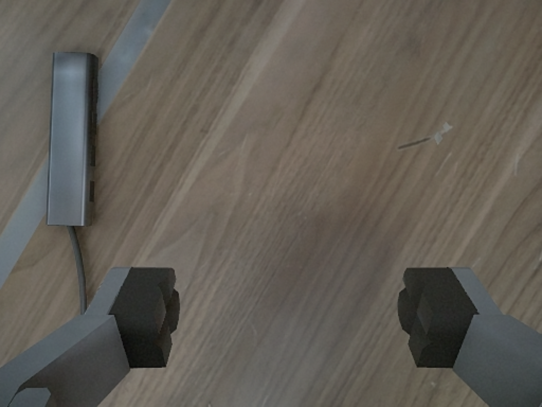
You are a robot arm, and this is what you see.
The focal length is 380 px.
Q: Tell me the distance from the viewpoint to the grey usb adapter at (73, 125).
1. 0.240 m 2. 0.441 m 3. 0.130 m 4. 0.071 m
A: 1. 0.240 m
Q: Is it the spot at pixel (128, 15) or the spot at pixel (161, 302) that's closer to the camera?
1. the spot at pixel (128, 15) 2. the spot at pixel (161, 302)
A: 2. the spot at pixel (161, 302)
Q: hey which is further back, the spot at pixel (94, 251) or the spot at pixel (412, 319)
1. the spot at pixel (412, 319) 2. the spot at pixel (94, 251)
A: 2. the spot at pixel (94, 251)
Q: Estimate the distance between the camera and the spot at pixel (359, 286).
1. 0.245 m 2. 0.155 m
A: 1. 0.245 m
